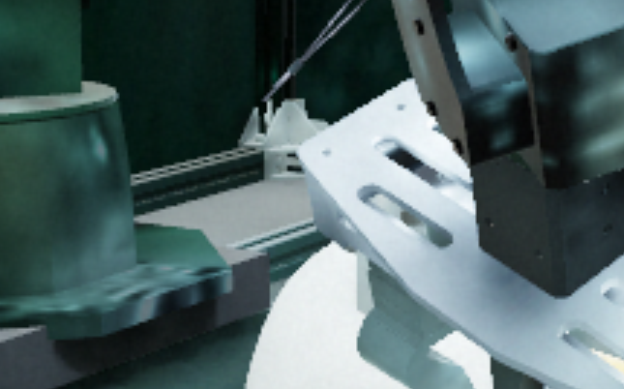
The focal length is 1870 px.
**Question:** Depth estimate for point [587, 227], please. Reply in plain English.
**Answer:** The depth is 0.408 m.

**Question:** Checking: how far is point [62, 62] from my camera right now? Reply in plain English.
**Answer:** The camera is 0.800 m from point [62, 62].

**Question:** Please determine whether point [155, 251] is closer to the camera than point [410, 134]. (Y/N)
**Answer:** N

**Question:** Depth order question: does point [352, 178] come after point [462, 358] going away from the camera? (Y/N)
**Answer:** N

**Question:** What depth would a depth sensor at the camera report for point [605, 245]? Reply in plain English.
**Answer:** Point [605, 245] sits about 0.415 m away.

